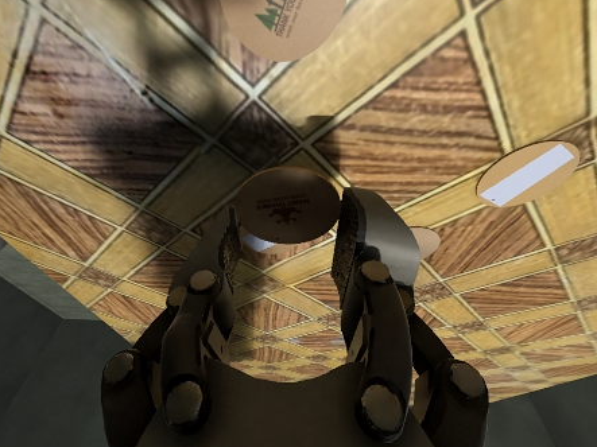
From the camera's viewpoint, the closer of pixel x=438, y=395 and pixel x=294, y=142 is pixel x=438, y=395.
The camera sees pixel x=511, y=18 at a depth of 0.11 m.
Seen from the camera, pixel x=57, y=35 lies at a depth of 0.10 m.
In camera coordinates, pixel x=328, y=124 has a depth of 0.15 m.
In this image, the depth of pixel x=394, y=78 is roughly 0.13 m.
